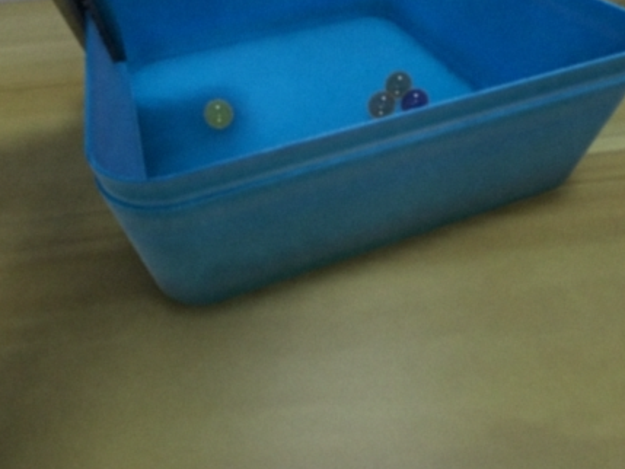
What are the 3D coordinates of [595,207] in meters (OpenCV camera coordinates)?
(0.117, -0.012, 0.166)

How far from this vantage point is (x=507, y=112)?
11.8 cm

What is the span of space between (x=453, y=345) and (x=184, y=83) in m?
0.203

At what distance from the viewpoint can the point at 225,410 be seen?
118mm

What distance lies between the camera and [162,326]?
133mm

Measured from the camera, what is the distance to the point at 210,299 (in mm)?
135

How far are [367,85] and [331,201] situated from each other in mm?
131

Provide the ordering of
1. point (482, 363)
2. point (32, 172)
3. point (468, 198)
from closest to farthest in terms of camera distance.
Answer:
point (482, 363) < point (468, 198) < point (32, 172)

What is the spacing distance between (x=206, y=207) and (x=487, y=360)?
0.100 m

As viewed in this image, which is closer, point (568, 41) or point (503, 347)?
point (503, 347)

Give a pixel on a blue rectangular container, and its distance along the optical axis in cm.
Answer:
(260, 178), 10.1 cm

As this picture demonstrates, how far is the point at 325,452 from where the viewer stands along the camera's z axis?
4.41 inches

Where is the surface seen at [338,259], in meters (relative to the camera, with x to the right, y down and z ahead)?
(0.009, 0.009, 0.147)

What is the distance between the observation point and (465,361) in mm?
128

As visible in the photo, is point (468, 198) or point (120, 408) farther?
point (468, 198)

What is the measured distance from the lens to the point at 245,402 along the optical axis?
0.119 meters

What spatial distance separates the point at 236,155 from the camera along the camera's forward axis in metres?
0.184

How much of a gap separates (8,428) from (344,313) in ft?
0.361
